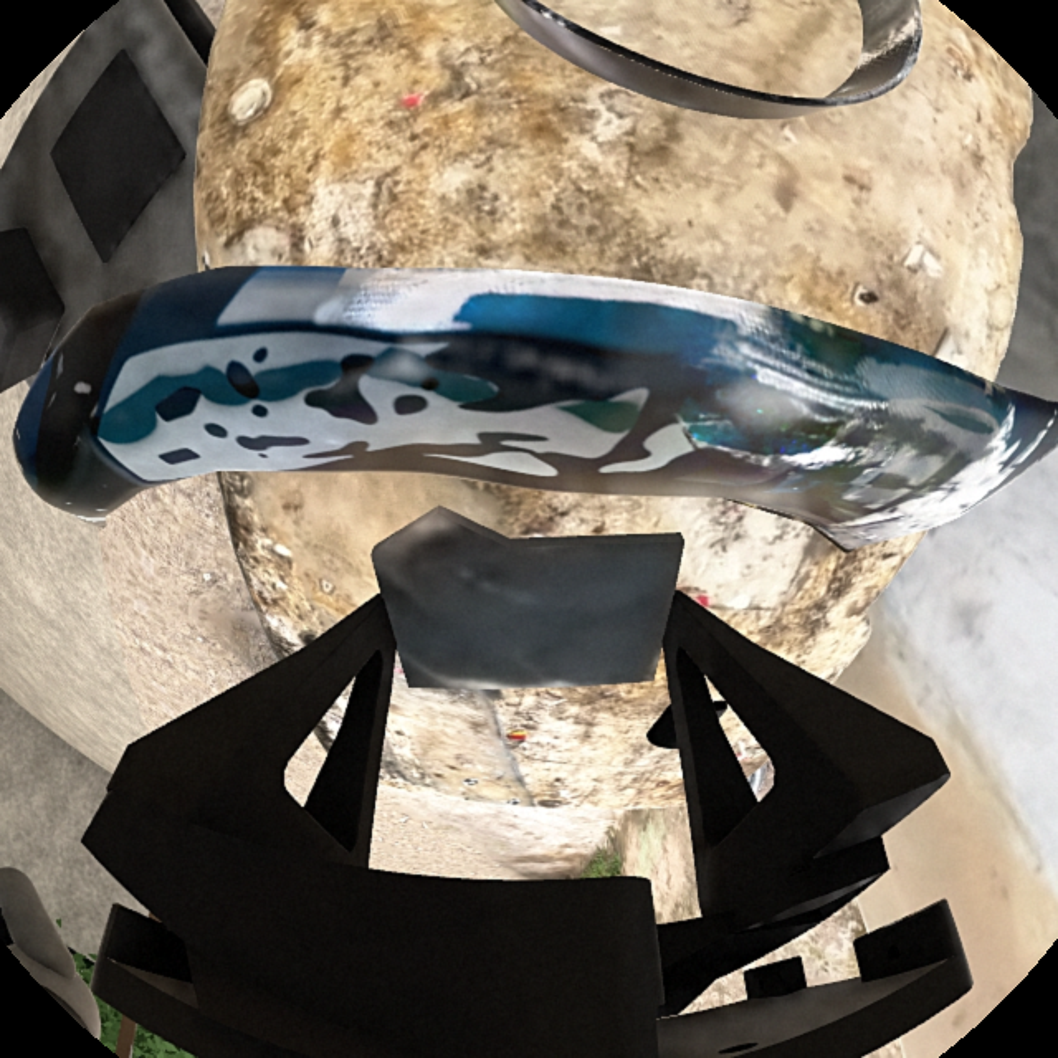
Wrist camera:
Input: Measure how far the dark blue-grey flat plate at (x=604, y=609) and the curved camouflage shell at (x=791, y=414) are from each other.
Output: Around 7.8 centimetres.
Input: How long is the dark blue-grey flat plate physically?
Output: That's around 7.2 centimetres.
